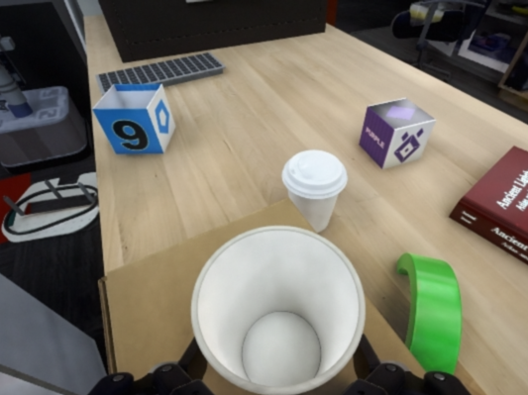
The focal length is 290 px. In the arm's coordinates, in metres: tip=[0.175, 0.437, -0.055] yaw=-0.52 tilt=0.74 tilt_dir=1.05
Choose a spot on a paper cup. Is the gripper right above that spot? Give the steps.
Paper cup: at (258, 322)
Where the gripper would land: (281, 359)
Error right in the image ≈ -0.019 m
Error up in the image ≈ 0.028 m
Image right, in the arm's axes = (cos(yaw), sin(yaw)) = (cos(-0.52), sin(-0.52)) = (0.868, -0.497)
Image up, in the arm's axes = (-sin(yaw), cos(yaw)) = (0.497, 0.868)
Move = error right · image right + error up · image up = -0.019 · (0.868, -0.497) + 0.028 · (0.497, 0.868) = (-0.003, 0.034) m
Goal = tip + move = (0.175, 0.437) + (-0.003, 0.034) = (0.172, 0.471) m
Length of the move = √((-0.003)² + 0.034²) = 0.034 m
Lined up (within 0.02 m)? 0.034 ≥ 0.02, so no
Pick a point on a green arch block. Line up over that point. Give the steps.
Green arch block: at (440, 334)
Where the gripper would land: (281, 359)
Error right in the image ≈ 0.143 m
Error up in the image ≈ 0.029 m
Image right, in the arm's axes = (cos(yaw), sin(yaw)) = (cos(-0.52), sin(-0.52)) = (0.868, -0.497)
Image up, in the arm's axes = (-sin(yaw), cos(yaw)) = (0.497, 0.868)
Move = error right · image right + error up · image up = 0.143 · (0.868, -0.497) + 0.029 · (0.497, 0.868) = (0.139, -0.046) m
Goal = tip + move = (0.175, 0.437) + (0.139, -0.046) = (0.314, 0.391) m
Length of the move = √(0.139² + (-0.046)²) = 0.146 m
Lined up before the move (within 0.02 m)? 0.146 ≥ 0.02, so no
